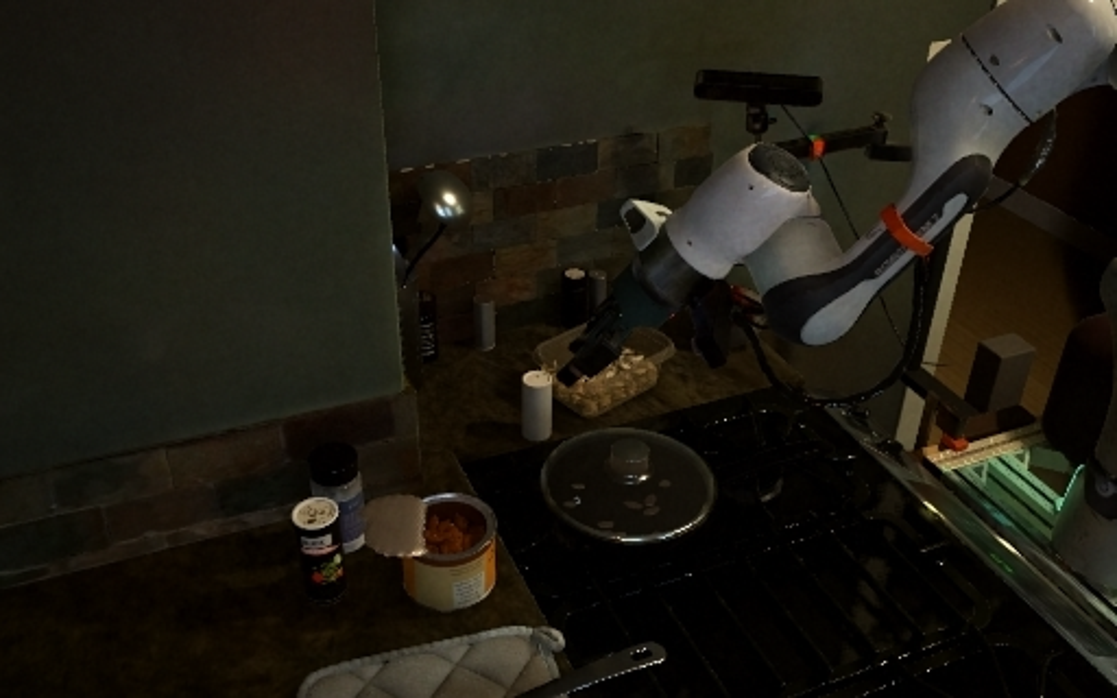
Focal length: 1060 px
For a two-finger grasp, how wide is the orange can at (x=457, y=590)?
105 mm.
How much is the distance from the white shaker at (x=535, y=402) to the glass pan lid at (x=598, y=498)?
259 mm.
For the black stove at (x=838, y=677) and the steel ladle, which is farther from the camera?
The steel ladle.
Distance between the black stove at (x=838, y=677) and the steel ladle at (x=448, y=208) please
747 mm.
